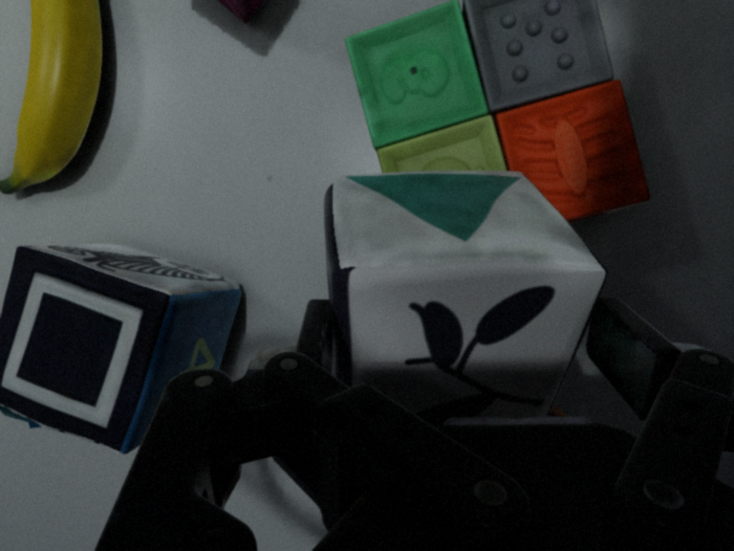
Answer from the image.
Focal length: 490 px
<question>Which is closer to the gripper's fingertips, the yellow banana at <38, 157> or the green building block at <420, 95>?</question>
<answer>the green building block</answer>
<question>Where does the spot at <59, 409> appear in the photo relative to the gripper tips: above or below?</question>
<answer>below</answer>
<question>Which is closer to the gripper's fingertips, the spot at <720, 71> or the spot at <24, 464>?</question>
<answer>the spot at <720, 71></answer>
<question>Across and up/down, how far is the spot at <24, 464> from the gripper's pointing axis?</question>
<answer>left: 25.2 centimeters, down: 15.5 centimeters</answer>
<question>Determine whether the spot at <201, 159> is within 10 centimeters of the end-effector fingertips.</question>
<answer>no</answer>
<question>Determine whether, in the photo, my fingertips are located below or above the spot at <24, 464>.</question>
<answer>above</answer>
